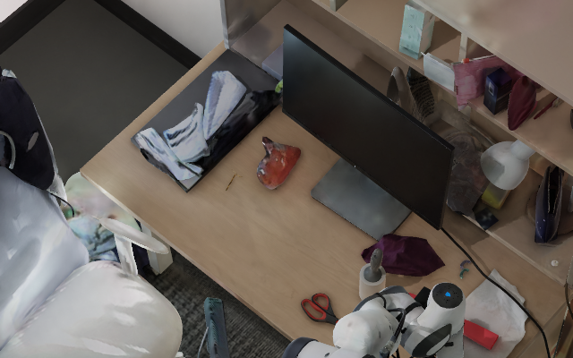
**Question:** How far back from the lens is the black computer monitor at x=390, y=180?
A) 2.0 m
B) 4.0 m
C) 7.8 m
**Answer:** B

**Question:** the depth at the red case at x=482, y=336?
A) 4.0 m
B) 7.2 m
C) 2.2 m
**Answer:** A

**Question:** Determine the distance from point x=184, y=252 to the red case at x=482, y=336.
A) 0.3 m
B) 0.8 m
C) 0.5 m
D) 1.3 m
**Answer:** B

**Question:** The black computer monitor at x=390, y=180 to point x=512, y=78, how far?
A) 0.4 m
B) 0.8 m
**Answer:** A

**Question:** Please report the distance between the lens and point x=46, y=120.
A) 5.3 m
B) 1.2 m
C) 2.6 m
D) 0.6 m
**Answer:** A

